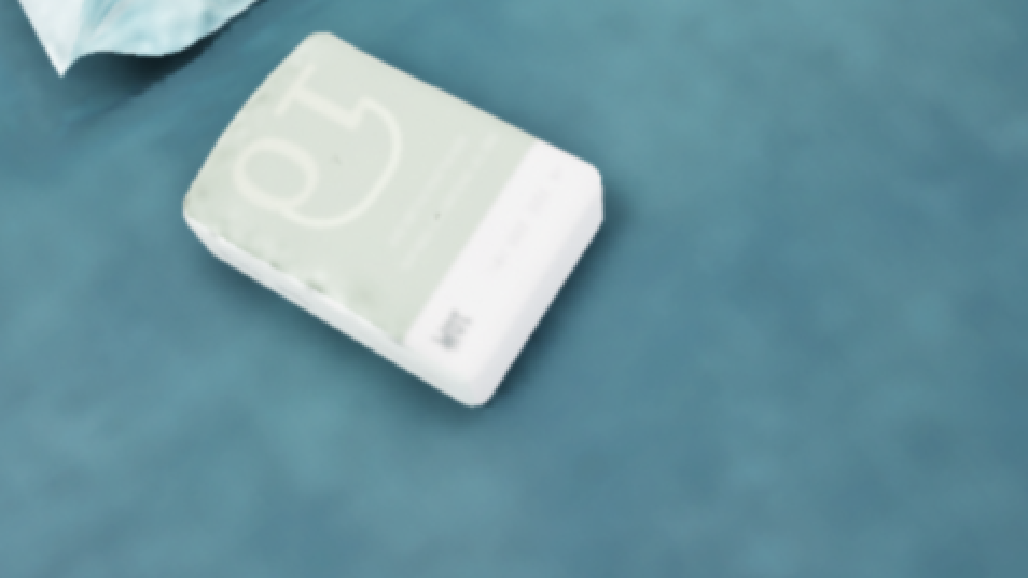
A gripper closing on the green small box at pixel (337, 182) needs an opening of about 52 millimetres.
The camera is separated from the green small box at pixel (337, 182) by 236 millimetres.
End to end, the green small box at pixel (337, 182) spans about 75 millimetres.
